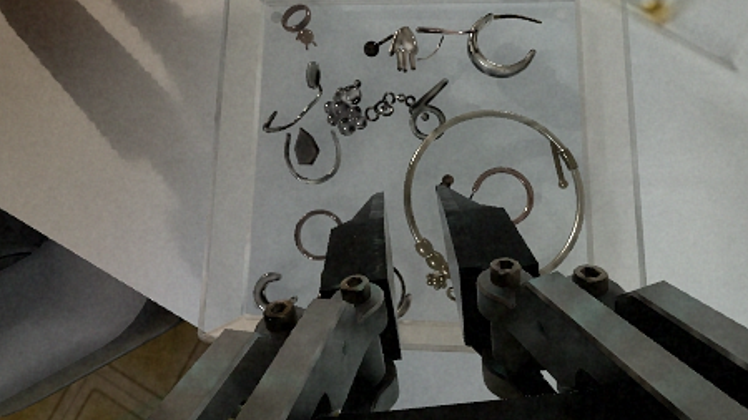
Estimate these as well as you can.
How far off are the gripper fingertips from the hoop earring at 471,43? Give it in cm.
~6 centimetres.
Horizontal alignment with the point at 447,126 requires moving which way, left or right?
Right.
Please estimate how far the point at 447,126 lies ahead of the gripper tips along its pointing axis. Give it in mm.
~15 millimetres.
